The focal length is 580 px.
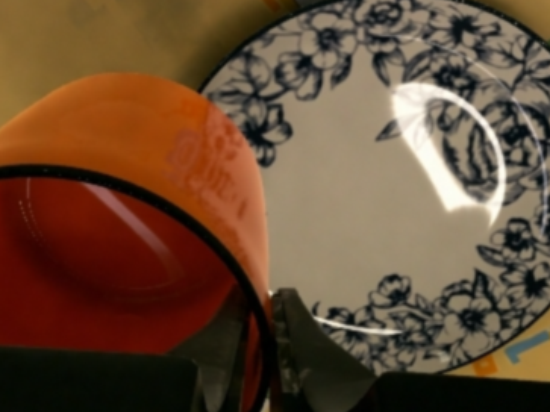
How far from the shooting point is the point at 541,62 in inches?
10.14

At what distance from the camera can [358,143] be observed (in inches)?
11.43

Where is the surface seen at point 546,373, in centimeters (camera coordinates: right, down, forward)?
(16.7, 10.3, 36.2)

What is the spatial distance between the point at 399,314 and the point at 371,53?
0.496 feet

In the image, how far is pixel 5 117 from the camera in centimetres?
29.4

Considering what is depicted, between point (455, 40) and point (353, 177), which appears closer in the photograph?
point (455, 40)

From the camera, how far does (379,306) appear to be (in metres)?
0.334

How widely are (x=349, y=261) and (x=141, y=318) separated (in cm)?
14.8

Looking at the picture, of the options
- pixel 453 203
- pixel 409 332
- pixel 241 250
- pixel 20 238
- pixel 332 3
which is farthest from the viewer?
pixel 409 332

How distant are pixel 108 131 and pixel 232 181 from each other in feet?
0.107

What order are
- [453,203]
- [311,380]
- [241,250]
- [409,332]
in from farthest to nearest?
[409,332] > [453,203] > [241,250] > [311,380]

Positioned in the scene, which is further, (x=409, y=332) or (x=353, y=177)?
(x=409, y=332)

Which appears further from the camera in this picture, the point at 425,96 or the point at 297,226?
the point at 297,226

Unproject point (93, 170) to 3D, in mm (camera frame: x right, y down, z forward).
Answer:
(-33, -6, 105)

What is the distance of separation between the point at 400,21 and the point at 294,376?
0.673 ft

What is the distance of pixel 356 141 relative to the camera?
0.952 ft

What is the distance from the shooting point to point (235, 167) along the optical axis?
0.495 ft

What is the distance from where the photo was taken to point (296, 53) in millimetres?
266

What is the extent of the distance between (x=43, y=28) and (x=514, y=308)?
284 mm

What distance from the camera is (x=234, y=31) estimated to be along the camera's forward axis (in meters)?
0.274

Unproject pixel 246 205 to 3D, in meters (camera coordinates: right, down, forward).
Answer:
(-0.007, 0.000, 0.142)

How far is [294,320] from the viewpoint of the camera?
4.59 inches
